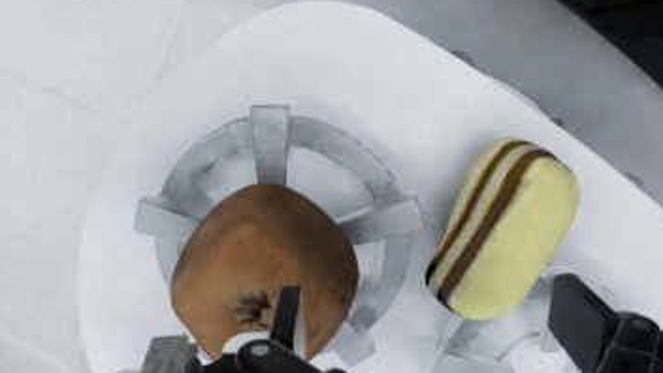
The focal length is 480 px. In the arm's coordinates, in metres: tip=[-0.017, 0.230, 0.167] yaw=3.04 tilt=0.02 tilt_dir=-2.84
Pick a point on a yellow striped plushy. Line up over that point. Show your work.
Yellow striped plushy: pixel (496, 249)
Going straight down, the gripper lands at: (399, 230)
Offset right in the picture ≈ 0.037 m
Offset up in the picture ≈ 0.002 m
Picture right, in the arm's axes = (cos(yaw), sin(yaw)) = (cos(3.04), sin(3.04)) = (-0.995, 0.101)
Picture up, in the arm's axes = (-sin(yaw), cos(yaw)) = (-0.101, -0.995)
Move = offset right × picture right + offset up × picture up = 0.037 × (-0.995, 0.101) + 0.002 × (-0.101, -0.995) = (-0.037, 0.002) m
New position = tip + move = (-0.017, 0.230) + (-0.037, 0.002) = (-0.054, 0.232) m
Length of the move = √((-0.037)² + 0.002²) = 0.037 m
Lined up to begin with (within 0.02 m)? 0.037 ≥ 0.02, so no
